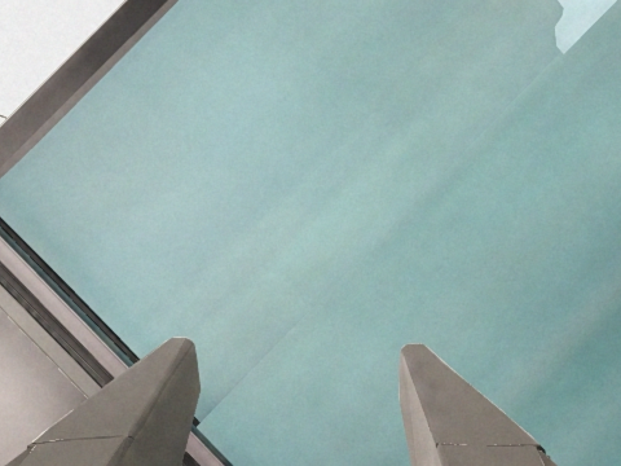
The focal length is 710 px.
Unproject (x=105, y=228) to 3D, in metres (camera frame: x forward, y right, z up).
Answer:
(0.286, -0.081, 0.002)

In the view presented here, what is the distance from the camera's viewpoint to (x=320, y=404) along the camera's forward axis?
0.920ft

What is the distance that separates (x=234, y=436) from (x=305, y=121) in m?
0.127

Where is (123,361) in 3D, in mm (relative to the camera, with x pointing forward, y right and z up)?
(272, -71, -49)

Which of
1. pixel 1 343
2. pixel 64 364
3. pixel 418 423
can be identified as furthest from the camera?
pixel 1 343

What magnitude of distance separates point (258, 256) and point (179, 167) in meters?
0.047

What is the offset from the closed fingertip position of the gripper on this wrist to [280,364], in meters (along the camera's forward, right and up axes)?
(0.179, -0.010, -0.034)

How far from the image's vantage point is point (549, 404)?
10.83 inches

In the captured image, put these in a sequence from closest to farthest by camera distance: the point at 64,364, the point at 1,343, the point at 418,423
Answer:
the point at 418,423 < the point at 64,364 < the point at 1,343

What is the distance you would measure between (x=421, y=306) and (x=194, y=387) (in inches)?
7.30

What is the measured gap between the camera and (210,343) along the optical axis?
0.283 meters

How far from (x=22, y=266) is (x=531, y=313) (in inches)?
7.74

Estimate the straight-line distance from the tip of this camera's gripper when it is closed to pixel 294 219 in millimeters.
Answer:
181

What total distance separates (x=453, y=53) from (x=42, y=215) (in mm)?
175

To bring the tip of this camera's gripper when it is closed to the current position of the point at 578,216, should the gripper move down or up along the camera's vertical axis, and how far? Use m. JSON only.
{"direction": "up", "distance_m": 0.024}

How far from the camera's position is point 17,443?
0.294m

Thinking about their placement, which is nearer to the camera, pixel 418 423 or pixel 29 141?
pixel 418 423

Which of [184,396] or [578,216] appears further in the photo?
[578,216]

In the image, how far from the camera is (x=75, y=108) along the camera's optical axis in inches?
11.30

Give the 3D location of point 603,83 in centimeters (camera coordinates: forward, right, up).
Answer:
(27.5, 11.5, 5.9)

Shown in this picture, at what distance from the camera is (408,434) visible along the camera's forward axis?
0.098 m

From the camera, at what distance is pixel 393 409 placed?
0.914 ft

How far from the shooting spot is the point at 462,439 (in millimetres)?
75

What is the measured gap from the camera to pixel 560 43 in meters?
0.276

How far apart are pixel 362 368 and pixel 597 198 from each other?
0.373 ft

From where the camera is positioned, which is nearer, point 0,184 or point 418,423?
point 418,423

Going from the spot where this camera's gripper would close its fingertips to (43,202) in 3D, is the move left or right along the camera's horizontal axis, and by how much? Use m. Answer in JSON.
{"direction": "left", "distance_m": 0.104}
